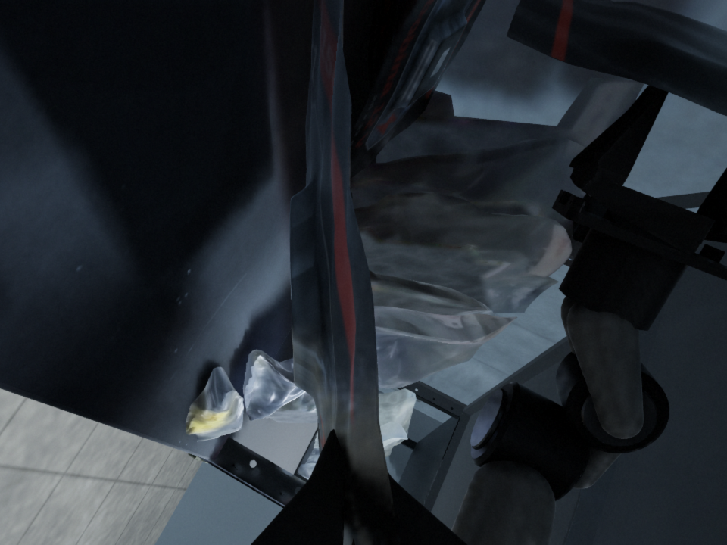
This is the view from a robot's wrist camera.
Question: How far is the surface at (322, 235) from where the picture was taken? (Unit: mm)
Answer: Around 179 mm.

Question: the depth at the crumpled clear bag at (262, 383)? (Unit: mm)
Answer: Around 495 mm.

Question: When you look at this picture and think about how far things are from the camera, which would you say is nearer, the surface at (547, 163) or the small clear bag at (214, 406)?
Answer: The small clear bag at (214, 406).

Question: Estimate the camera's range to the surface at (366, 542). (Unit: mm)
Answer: Around 107 mm.

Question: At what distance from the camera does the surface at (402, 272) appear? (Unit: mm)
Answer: Around 679 mm.

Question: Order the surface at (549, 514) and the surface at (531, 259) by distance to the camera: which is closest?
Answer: The surface at (549, 514).

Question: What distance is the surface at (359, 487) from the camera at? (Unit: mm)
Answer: Around 105 mm.

